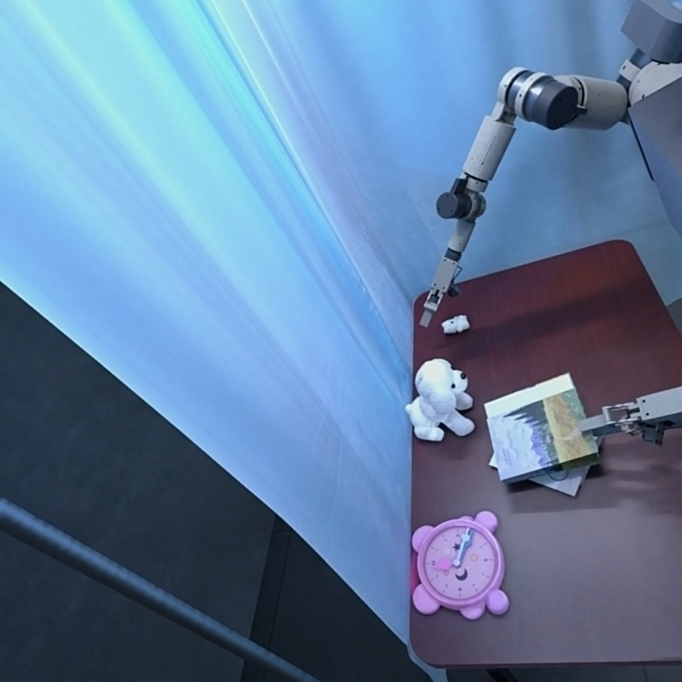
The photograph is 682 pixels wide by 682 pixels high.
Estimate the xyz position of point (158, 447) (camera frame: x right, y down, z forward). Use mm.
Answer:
(-624, 362, 1713)

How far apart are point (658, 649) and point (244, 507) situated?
1.567m

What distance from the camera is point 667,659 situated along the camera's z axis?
75.7 centimetres

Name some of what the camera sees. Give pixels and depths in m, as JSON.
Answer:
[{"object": "photo album", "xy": [543, 413], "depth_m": 1.009}, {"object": "pink clock", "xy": [453, 551], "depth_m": 1.001}, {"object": "white plush dog", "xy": [428, 415], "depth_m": 1.174}]

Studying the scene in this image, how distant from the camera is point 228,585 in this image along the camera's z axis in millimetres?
1855

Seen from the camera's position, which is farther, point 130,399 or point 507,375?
point 130,399

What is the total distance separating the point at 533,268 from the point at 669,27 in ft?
2.999

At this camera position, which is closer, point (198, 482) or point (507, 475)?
point (507, 475)

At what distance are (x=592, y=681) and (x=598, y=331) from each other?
3.141 ft

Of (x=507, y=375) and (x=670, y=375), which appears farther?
(x=507, y=375)

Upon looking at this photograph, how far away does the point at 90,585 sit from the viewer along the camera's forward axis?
137.5 centimetres

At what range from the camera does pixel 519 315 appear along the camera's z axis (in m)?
1.378

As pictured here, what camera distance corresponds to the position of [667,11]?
63.2 cm

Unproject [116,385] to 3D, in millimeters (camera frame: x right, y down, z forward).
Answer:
(-723, 143, 1619)

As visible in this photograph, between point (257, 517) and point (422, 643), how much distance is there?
4.279 feet

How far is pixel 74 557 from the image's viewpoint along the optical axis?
1.560 feet

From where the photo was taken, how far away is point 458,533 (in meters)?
1.023

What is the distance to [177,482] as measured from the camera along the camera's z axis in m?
1.753
